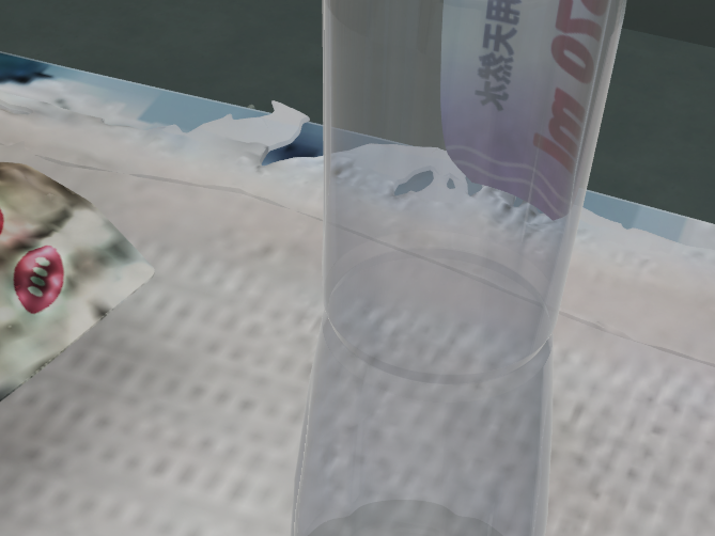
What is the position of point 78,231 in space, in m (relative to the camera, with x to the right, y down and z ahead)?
(-0.079, -0.011, 0.477)

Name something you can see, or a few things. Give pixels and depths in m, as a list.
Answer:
- clear plastic bottle (472, 203): 0.327 m

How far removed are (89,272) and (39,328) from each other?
0.083ft

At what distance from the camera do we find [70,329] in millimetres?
448

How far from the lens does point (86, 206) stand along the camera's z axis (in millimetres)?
487

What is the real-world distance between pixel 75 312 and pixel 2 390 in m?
0.035

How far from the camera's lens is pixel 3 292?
0.445m

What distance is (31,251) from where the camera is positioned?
46.2cm

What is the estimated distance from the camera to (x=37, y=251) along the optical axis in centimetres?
46.3

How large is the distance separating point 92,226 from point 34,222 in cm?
1.6

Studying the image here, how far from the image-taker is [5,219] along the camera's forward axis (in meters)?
0.470

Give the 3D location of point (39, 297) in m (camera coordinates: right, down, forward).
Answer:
(-0.086, 0.008, 0.451)

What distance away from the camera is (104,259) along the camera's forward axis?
46.9cm

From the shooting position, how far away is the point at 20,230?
1.538 ft

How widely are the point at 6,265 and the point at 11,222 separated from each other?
0.069 feet
